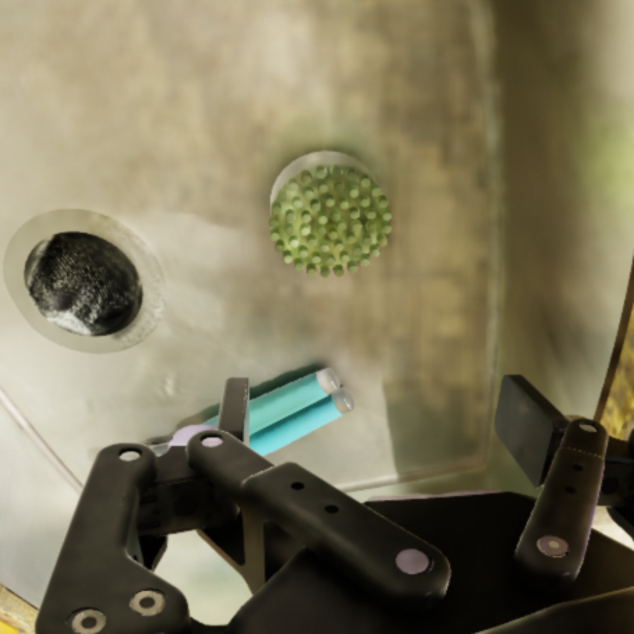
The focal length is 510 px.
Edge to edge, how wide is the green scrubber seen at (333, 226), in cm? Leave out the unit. 6.1
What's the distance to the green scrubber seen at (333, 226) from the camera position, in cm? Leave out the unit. 25.8
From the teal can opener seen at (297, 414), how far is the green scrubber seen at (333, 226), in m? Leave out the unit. 0.163
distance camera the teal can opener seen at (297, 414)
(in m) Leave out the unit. 0.374
